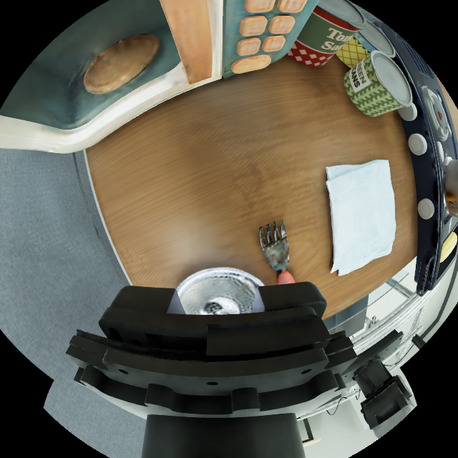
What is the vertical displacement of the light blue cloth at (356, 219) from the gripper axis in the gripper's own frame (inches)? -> 3.3 in up
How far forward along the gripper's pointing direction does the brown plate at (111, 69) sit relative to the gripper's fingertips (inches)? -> 1.1 in
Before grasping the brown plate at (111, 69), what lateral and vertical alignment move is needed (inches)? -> 3.8 in left / 9.0 in up
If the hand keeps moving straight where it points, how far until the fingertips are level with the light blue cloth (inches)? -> 0.9 in
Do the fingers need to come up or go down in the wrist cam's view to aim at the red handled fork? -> up
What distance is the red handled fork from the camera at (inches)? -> 6.2 in
